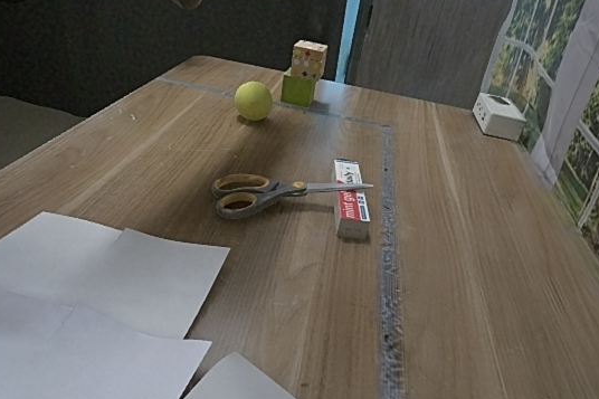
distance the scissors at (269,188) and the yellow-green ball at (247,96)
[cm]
24.3 centimetres
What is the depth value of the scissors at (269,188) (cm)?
52.1 centimetres
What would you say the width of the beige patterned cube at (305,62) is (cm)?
6.6 centimetres
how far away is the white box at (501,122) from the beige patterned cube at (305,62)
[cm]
40.0 centimetres
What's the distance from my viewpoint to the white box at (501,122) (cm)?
83.1 centimetres
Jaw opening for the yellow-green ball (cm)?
6.3 centimetres
